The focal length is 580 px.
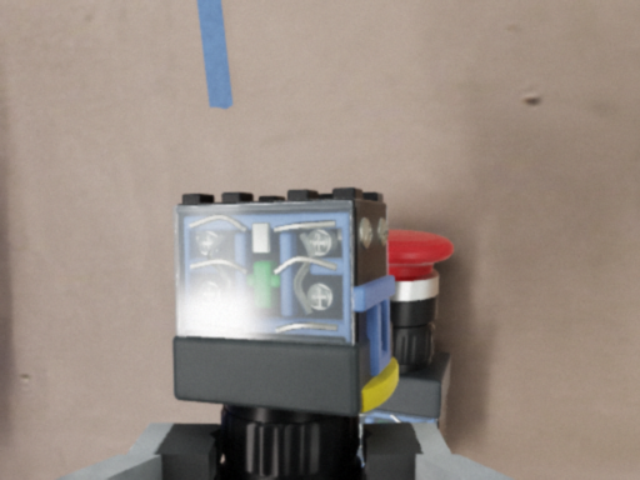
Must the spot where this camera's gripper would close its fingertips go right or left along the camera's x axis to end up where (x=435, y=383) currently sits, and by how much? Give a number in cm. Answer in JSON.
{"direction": "right", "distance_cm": 4.0}

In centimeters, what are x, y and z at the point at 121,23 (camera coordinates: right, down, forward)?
(-8.0, -8.7, 23.5)

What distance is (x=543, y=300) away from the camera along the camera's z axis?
0.633 ft

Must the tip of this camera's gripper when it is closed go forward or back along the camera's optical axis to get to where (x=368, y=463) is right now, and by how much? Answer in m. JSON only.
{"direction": "back", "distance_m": 0.018}

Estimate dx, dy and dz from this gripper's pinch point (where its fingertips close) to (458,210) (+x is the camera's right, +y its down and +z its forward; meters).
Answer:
(0.053, -0.055, 0.078)

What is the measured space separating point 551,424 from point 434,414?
48 millimetres

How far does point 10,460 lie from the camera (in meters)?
0.273

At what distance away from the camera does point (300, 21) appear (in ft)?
0.693

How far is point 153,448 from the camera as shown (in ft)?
0.340

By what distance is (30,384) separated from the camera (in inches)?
10.45

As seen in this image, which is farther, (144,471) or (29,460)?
(29,460)

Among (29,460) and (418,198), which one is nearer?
(418,198)

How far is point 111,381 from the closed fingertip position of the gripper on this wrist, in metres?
0.156

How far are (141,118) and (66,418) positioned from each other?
137 millimetres

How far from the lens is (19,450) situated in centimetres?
27.1

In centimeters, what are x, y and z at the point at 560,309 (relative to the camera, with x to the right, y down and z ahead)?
(7.9, 2.3, 19.1)

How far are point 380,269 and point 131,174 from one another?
0.512 feet

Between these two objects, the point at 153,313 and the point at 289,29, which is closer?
the point at 289,29

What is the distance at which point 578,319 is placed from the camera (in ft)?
0.624

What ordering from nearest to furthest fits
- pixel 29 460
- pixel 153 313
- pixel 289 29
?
pixel 289 29 → pixel 153 313 → pixel 29 460

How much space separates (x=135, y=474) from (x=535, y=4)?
17.6cm

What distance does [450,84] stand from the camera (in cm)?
19.6

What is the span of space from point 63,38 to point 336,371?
0.212m

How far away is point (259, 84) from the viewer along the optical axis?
21.8cm

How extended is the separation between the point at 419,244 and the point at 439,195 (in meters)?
0.034

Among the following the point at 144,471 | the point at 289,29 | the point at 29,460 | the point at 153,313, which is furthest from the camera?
the point at 29,460

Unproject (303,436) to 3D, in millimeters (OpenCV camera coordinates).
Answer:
(-3, 35, 103)
